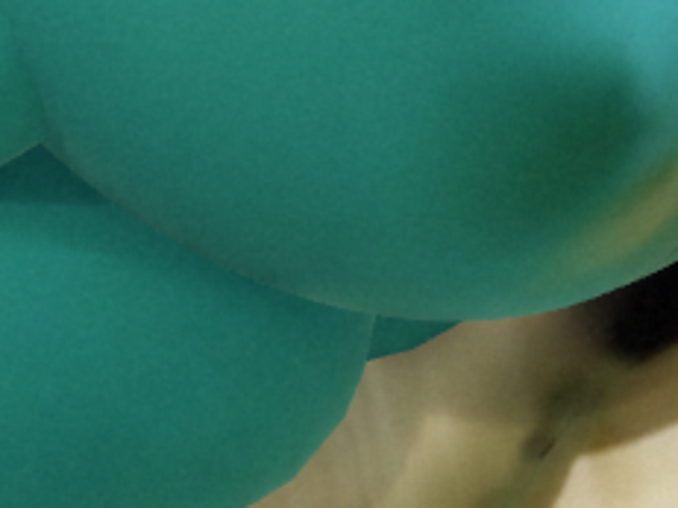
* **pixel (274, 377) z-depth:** 56.4 centimetres
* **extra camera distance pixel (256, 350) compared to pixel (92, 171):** 10.4 centimetres
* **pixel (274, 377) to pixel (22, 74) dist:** 20.5 centimetres
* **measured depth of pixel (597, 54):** 40.0 centimetres
